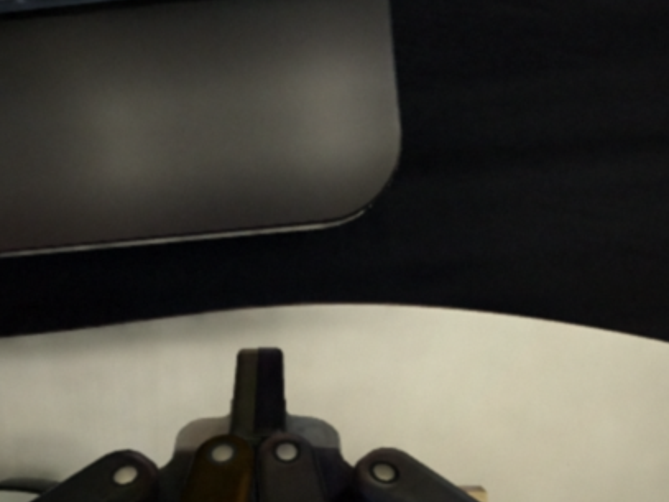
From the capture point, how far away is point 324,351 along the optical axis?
1.007ft

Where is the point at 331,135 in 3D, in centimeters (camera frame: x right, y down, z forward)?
(-0.1, -3.0, 15.9)

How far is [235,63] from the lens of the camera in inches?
6.23

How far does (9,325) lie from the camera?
1.006 metres

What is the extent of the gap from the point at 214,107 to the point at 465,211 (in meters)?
0.965

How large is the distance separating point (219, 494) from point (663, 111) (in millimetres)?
1211

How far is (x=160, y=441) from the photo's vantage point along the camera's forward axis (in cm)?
29.8

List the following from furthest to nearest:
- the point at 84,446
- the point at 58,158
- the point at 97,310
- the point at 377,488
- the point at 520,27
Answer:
the point at 520,27
the point at 97,310
the point at 84,446
the point at 58,158
the point at 377,488

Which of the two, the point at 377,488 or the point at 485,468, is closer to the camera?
the point at 377,488

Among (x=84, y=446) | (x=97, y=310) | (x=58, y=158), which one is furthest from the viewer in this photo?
(x=97, y=310)

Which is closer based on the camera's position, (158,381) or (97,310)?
(158,381)

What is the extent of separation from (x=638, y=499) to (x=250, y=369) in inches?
10.32

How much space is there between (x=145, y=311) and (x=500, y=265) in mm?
630

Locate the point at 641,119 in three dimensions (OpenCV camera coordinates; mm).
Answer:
(532, -228, 1120)

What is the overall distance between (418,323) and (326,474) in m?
0.198

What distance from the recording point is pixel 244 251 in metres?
1.049

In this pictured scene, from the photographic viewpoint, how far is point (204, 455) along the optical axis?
0.115m

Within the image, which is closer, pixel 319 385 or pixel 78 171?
pixel 78 171

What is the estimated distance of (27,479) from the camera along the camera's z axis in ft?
0.917

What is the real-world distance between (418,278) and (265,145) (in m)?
0.934

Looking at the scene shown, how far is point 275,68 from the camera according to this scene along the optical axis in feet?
0.522

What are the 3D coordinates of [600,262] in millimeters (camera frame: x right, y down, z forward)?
(460, 22, 1103)

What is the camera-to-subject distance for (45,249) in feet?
0.503
